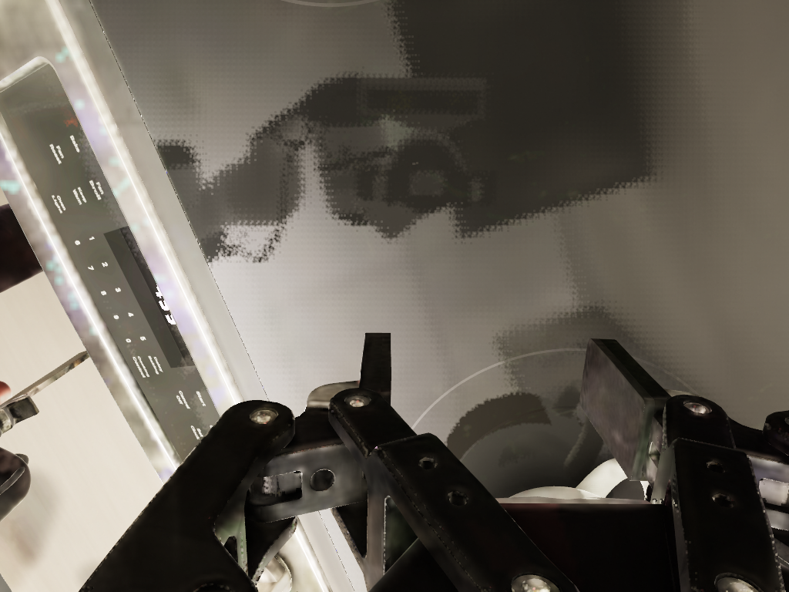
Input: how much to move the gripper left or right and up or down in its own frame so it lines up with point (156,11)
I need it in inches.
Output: left by 5.6in, up by 4.5in
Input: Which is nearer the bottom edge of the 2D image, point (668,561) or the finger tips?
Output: point (668,561)
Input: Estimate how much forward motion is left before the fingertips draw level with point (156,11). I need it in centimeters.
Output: 17.2cm
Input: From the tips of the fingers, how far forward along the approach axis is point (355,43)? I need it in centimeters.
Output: 16.9cm
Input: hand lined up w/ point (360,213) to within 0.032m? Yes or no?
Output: no
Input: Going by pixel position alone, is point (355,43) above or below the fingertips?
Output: above
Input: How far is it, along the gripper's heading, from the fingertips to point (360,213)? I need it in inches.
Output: 6.6in
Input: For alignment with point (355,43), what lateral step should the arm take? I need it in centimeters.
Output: left by 4.2cm
